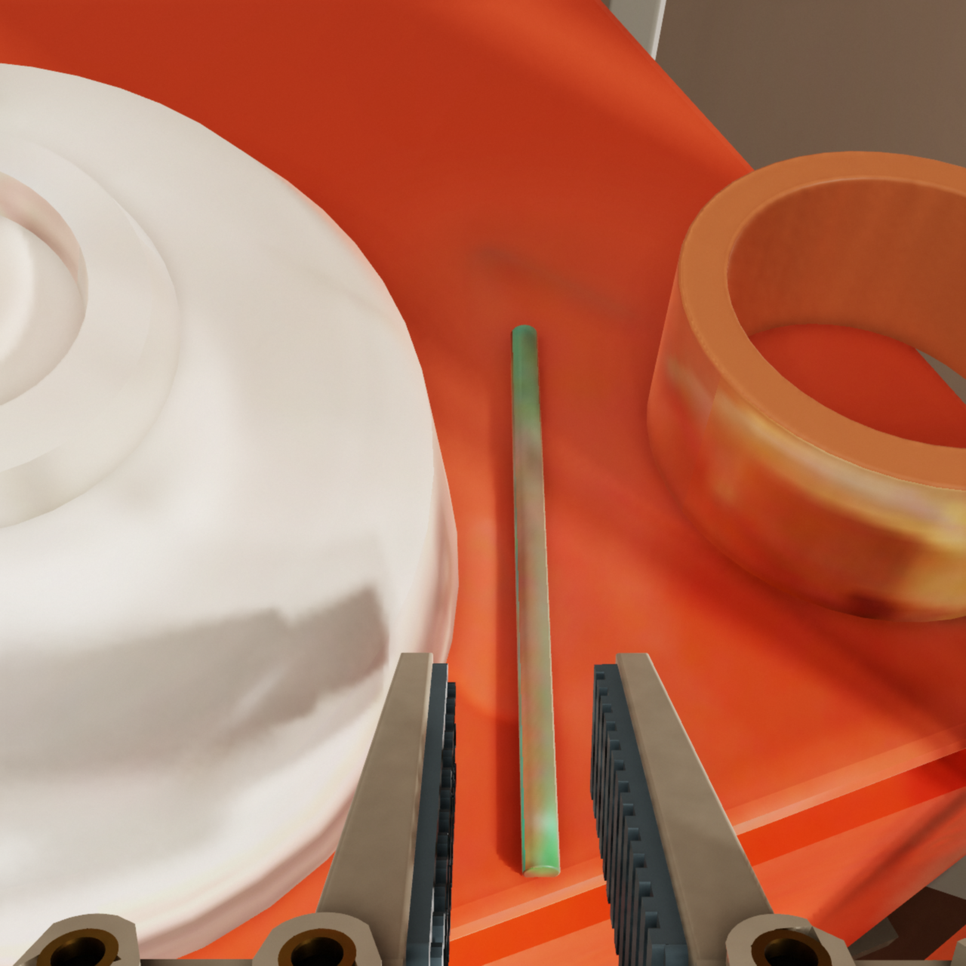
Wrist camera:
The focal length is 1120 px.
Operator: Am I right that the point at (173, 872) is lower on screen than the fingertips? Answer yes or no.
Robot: Yes.
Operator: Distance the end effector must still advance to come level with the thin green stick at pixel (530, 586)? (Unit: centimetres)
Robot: Approx. 7.8 centimetres.
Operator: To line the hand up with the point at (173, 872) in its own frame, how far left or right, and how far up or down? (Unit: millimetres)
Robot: Shift 51 millimetres to the left and 29 millimetres down.
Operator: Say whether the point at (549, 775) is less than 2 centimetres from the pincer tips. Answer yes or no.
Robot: No
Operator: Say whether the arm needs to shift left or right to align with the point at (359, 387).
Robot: Easy: left.
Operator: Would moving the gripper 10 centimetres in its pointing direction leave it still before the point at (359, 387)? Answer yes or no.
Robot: No
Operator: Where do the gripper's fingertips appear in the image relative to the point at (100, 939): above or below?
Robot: The gripper's fingertips appear above the point at (100, 939) in the image.
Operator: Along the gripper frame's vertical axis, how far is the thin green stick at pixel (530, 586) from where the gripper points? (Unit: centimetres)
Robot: The gripper should go 1.3 centimetres down.
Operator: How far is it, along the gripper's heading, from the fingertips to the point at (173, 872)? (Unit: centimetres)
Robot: Still 1.0 centimetres.
